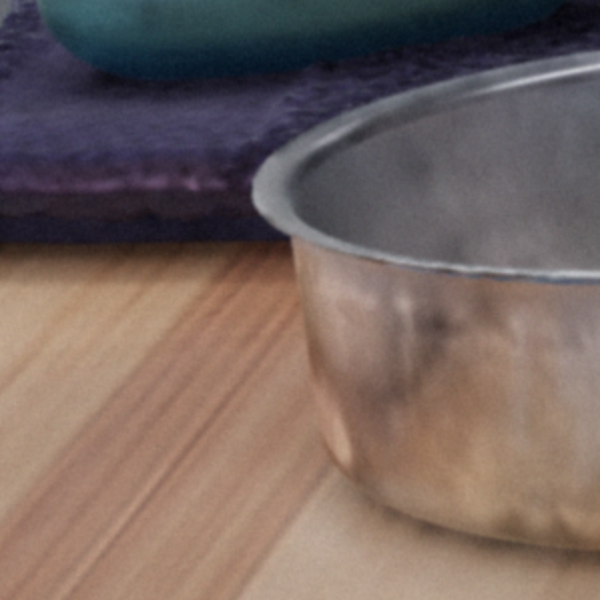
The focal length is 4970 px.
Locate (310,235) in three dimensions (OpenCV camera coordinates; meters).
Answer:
(0.001, -0.006, 0.481)

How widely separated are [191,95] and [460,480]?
151 millimetres

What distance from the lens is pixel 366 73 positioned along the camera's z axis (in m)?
0.62

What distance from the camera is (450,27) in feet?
2.05

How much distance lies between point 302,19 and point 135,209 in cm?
3.9

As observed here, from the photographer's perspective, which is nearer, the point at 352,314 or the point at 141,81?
the point at 352,314

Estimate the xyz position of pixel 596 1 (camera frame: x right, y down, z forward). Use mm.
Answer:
(39, -39, 647)

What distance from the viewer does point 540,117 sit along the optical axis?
0.54 m

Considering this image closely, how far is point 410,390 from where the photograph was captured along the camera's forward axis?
0.48 m

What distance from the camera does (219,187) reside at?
1.918ft

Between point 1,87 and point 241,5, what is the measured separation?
0.113 feet

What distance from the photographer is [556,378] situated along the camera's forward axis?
18.32 inches

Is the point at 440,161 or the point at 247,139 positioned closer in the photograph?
the point at 440,161

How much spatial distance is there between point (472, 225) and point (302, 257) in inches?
1.98

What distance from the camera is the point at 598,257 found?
0.55 metres

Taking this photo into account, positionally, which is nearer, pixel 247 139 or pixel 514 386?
pixel 514 386

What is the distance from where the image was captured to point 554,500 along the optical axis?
1.542 ft
